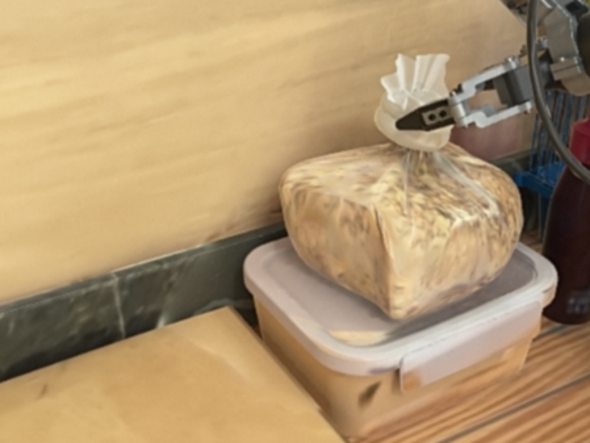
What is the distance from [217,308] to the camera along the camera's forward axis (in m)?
0.82

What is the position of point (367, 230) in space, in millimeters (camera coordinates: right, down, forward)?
(58, 8, 656)

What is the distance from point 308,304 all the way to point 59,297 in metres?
0.23

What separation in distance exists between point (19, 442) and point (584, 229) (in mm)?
556

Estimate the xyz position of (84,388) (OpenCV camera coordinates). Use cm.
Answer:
(-18.8, 14.9, 70.7)

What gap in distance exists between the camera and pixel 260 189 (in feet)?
2.64

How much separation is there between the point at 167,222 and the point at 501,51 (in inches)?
16.45

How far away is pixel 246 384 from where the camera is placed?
711 millimetres

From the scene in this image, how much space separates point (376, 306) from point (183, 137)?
0.23 metres

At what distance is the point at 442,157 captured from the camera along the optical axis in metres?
0.71

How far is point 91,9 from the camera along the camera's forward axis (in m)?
0.64

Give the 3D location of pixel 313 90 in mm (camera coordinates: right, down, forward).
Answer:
(17, -129, 787)

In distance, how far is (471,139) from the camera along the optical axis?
92.8 centimetres

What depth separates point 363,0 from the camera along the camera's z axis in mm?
773

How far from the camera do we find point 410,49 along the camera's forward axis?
2.716ft

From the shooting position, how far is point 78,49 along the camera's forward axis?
0.65m
